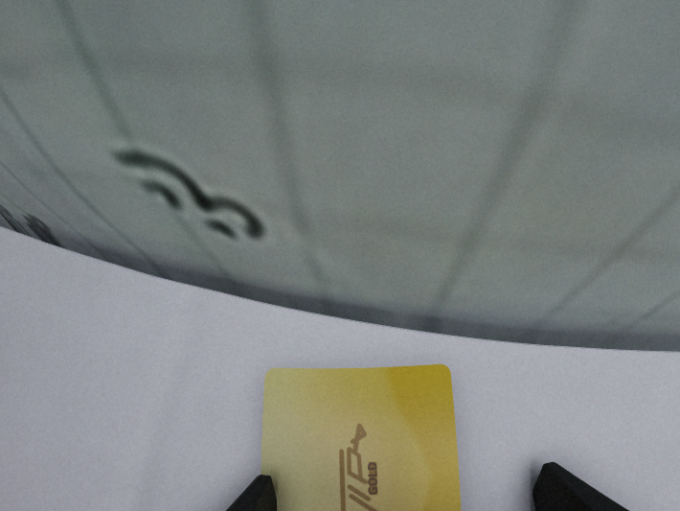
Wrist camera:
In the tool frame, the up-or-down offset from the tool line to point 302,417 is 0.4 inches up.
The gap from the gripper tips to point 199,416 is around 2.6 inches.
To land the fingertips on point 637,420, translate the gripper 3.0 inches right, 0.1 inches up and 0.4 inches forward.
